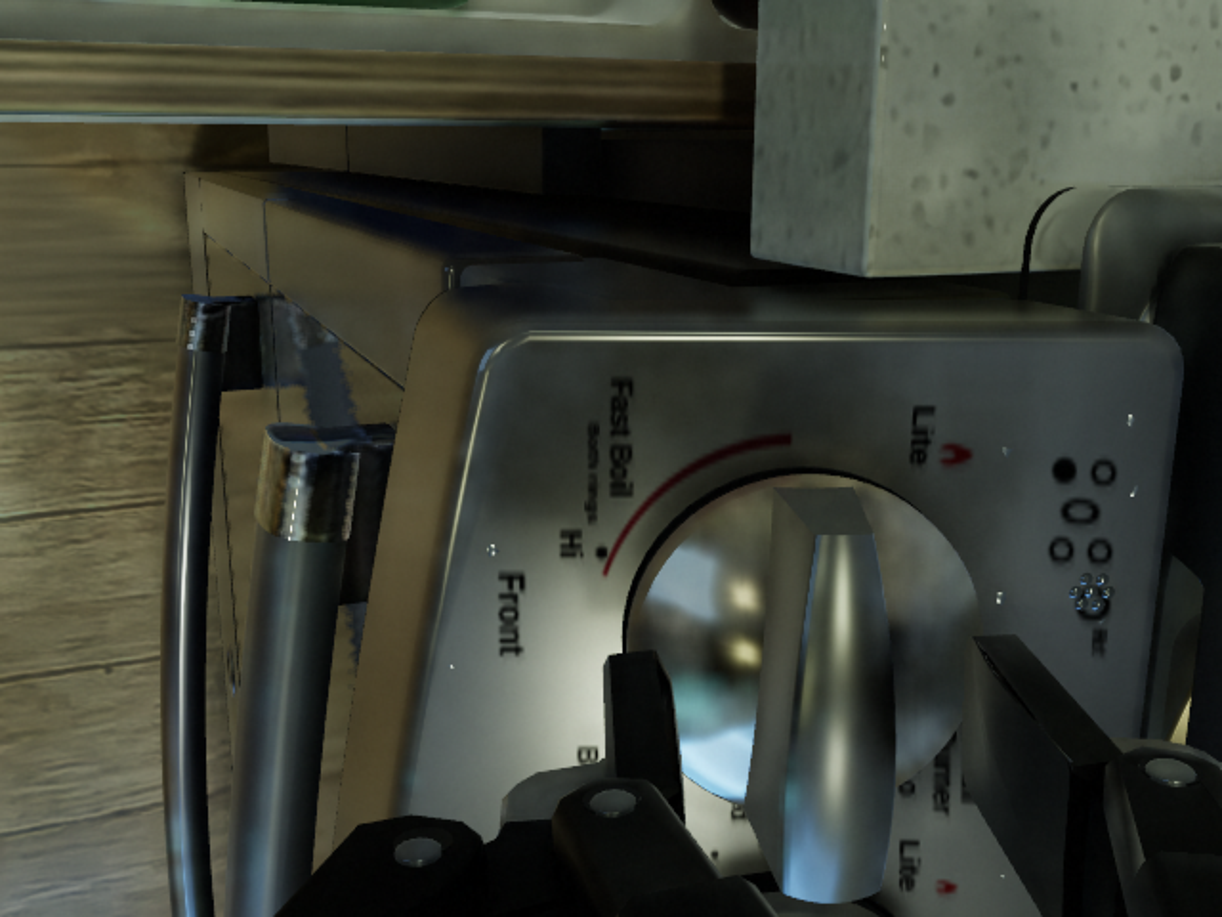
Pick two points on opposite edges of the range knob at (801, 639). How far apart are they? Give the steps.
Real size ≈ 5.3 cm
Edge pixels: (724, 800), (878, 483)
Apparent size = √((878 − 724)² + (800 − 483)²) = 352 px
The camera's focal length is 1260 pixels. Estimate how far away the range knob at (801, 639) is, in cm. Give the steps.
Distance from the camera = focal length × real size / apparent size = 1260 × 5.3 / 352 = 19.0 cm
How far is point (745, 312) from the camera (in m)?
0.196
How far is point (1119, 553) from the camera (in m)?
0.196
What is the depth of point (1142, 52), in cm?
21.4
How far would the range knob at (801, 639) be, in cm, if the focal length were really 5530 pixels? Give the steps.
Distance from the camera = focal length × real size / apparent size = 5530 × 5.3 / 352 = 83.3 cm
